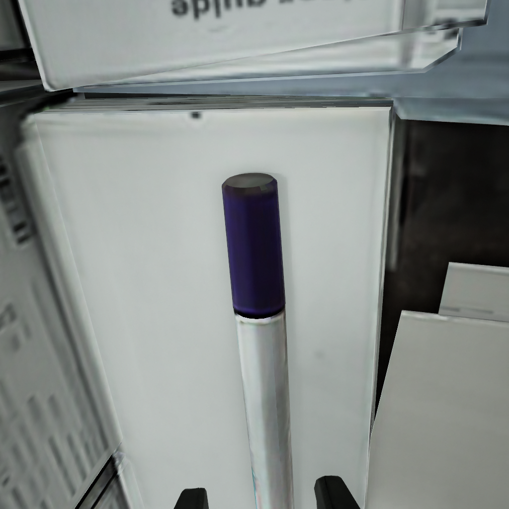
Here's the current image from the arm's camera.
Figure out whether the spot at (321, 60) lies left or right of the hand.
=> Right, as far as I can tell.
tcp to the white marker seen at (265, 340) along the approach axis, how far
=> 25 mm forward.
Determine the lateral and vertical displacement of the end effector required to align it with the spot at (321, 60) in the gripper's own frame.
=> The sideways and vertical offset from the gripper's axis to the spot at (321, 60) is 13 mm to the right and 84 mm up.
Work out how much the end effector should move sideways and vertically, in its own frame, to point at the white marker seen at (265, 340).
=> To center the white marker seen at (265, 340) on the tool axis, the gripper moves 2 mm to the right and 23 mm up.
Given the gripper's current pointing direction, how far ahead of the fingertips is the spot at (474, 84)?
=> Looks like 30 mm.
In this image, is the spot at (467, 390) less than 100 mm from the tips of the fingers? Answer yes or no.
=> Yes.
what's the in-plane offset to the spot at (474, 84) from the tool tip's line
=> The offset is 43 mm to the right and 79 mm up.
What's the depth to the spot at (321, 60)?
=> 90 mm.
